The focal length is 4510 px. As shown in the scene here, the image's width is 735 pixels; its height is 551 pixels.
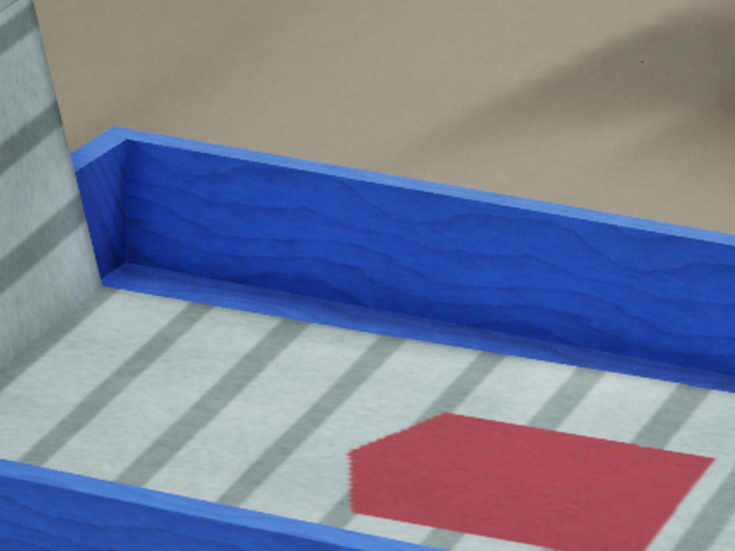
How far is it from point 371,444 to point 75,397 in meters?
0.076

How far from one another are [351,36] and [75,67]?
9.2 centimetres

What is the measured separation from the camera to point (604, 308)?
115.7 centimetres

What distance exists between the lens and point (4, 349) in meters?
1.115

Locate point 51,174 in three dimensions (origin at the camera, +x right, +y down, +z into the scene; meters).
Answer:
(-0.080, -0.026, 1.144)

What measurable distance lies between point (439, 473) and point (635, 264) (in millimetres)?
114

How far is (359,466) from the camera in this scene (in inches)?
41.84

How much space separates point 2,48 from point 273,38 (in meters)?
0.295

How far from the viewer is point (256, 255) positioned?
119.4 cm

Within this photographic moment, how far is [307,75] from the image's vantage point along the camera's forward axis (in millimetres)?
1379

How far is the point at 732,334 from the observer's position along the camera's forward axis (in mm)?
1144

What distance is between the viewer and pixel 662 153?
132.1 centimetres

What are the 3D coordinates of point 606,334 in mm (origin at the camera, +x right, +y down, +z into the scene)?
(61, 15, 1159)

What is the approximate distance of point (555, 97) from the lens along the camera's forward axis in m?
1.366

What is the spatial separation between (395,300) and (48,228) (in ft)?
0.323

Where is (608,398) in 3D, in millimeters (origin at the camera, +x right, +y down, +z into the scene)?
(59, 30, 1108)

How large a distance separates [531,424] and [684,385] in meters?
0.048

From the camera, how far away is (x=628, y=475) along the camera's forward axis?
3.488ft
